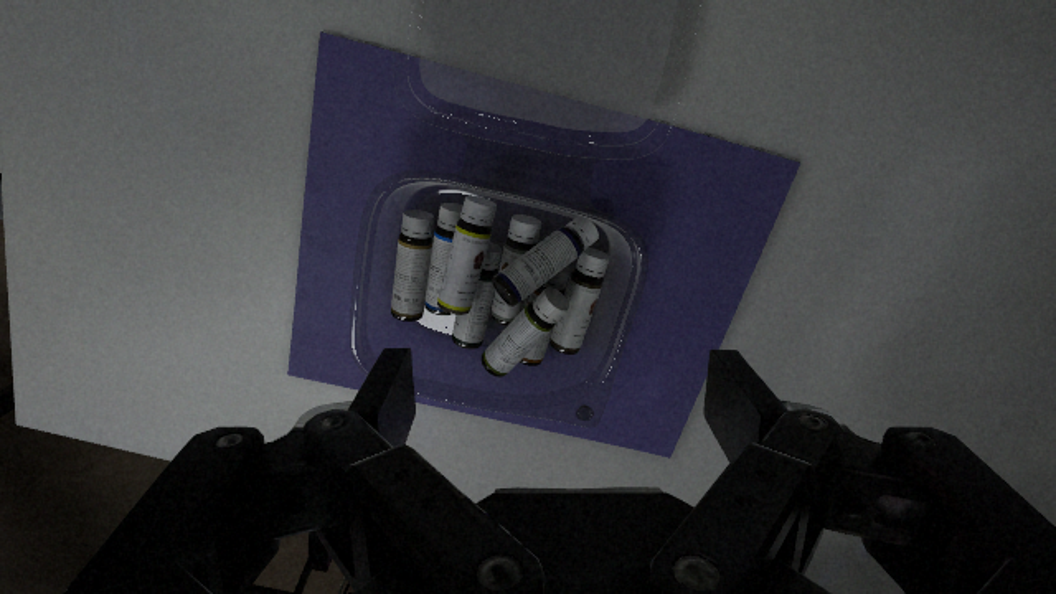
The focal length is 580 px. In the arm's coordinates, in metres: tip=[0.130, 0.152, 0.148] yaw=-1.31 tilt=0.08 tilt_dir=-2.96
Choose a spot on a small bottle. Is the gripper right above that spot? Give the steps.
Small bottle: at (527, 319)
Spot straight below the gripper: (544, 202)
Error right in the image ~ -0.012 m
Error up in the image ~ -0.083 m
Image right, in the arm's axes = (cos(yaw), sin(yaw)) = (cos(-1.31), sin(-1.31)) = (0.258, -0.966)
Image up, in the arm's axes = (-sin(yaw), cos(yaw)) = (0.966, 0.258)
Move = error right * image right + error up * image up = -0.012 * (0.258, -0.966) + (-0.083) * (0.966, 0.258) = (-0.083, -0.010) m
Goal = tip + move = (0.130, 0.152) + (-0.083, -0.010) = (0.047, 0.142) m
Distance to move = sqrt((-0.083)**2 + (-0.010)**2) = 0.084 m
Lined up (within 0.02 m)? 0.084 >= 0.02, so no
